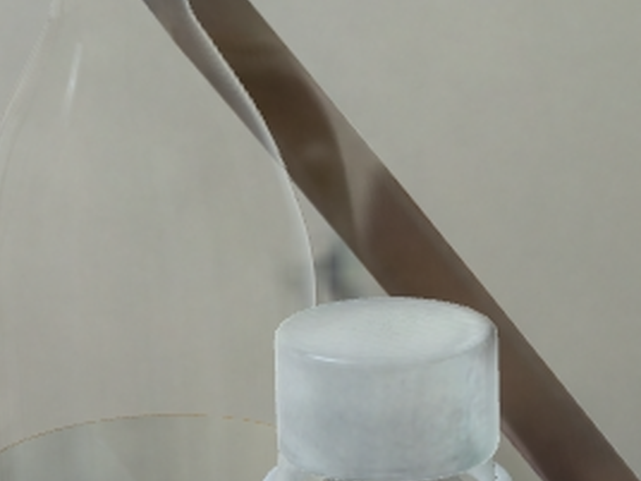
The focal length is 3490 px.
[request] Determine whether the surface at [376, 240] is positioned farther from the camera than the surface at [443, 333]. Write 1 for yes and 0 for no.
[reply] 1
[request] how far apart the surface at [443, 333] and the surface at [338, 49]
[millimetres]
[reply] 479
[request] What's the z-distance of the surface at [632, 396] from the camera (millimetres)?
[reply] 940
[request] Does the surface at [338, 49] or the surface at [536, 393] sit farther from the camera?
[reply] surface at [338, 49]
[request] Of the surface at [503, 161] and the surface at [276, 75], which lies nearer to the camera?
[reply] surface at [276, 75]
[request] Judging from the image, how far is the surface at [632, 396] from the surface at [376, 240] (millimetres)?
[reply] 282
